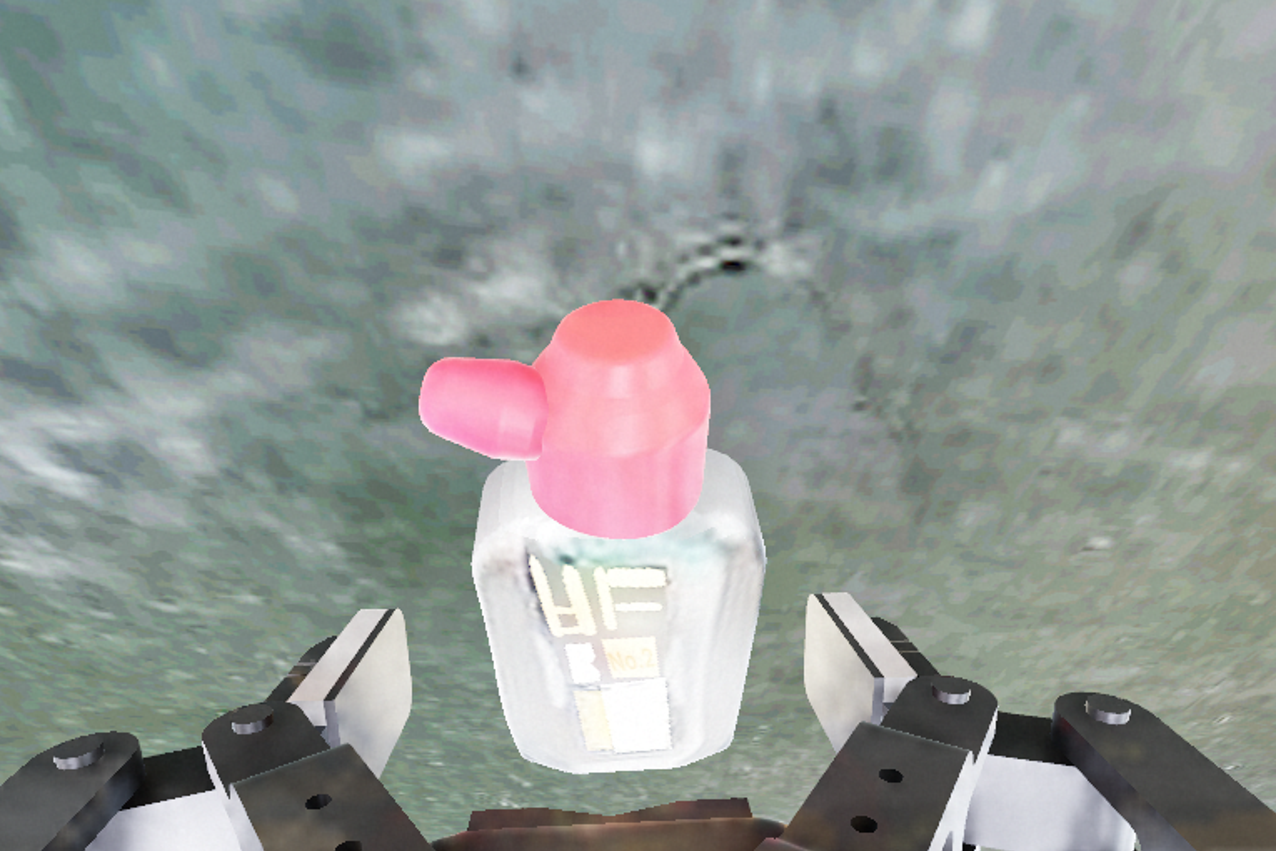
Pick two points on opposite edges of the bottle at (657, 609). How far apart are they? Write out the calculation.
True span: about 4.8 cm
Edges: (485, 620), (760, 604)
Span in the image = sqrt((760 - 485)^2 + (620 - 604)^2) = 275 px
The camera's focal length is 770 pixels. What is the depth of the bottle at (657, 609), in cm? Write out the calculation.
Depth = focal length * true span / span in the image = 770 * 4.8 / 275 = 13.4 cm
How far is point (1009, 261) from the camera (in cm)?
11.9
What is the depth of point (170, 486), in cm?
14.4
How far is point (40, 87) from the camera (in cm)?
9.5
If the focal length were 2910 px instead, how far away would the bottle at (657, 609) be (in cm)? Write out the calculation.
Depth = focal length * true span / span in the image = 2910 * 4.8 / 275 = 50.8 cm
